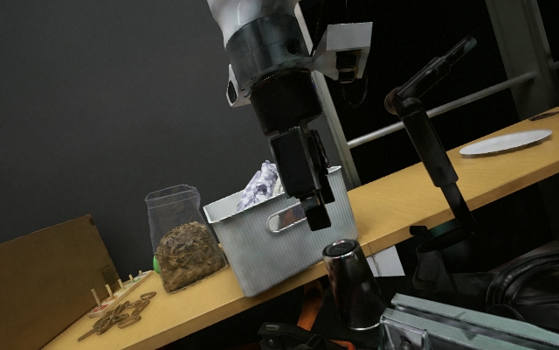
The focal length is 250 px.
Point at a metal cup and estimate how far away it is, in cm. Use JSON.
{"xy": [354, 294], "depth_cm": 28.8}
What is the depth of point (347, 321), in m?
0.301
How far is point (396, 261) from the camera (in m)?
0.515
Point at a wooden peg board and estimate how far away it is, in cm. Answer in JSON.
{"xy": [102, 307], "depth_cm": 66.1}
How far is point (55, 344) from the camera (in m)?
0.575
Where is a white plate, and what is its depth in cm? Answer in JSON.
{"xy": [513, 143], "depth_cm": 78.5}
